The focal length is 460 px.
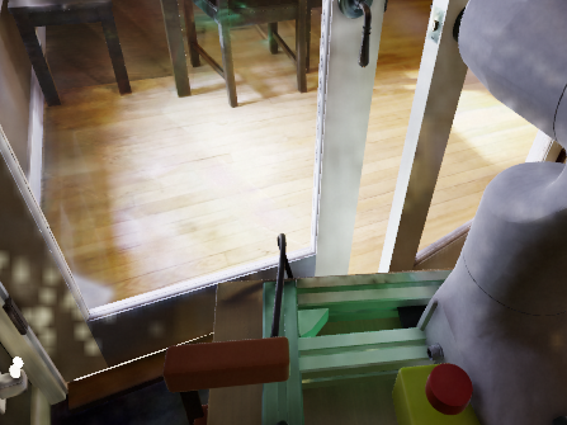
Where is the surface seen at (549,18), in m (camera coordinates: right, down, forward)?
(0.166, -0.121, 0.251)

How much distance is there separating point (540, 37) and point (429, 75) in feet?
1.726

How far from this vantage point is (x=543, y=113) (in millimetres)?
271

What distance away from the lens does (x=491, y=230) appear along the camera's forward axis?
34.8 centimetres

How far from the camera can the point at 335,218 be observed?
3.870 ft

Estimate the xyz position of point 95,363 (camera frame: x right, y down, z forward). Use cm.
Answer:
(-43.3, 35.8, 125.2)

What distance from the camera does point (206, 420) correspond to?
1.636 feet

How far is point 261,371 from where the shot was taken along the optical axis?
1.361 feet

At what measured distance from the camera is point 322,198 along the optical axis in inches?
43.78

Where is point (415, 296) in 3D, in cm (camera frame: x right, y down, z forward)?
(15.9, 9.5, 52.2)

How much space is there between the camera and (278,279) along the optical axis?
1.579 ft

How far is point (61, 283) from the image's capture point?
3.390 ft

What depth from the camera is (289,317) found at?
51.0 cm
